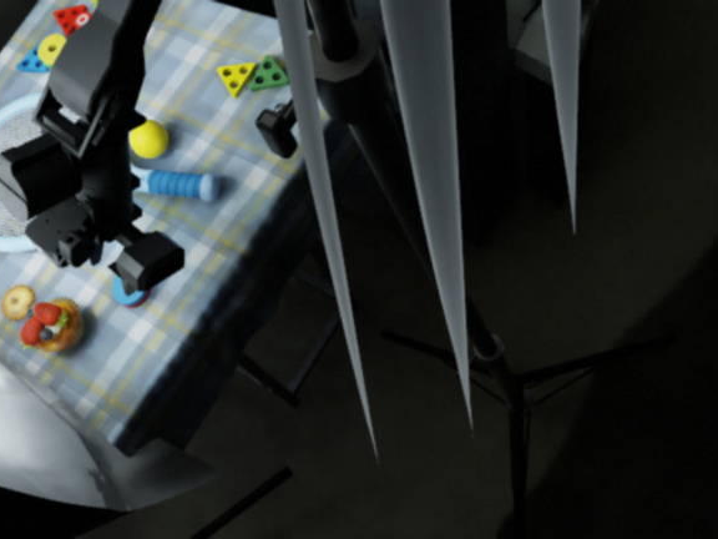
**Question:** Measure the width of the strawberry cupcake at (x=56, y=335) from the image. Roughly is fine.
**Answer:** I'd say 7 cm.

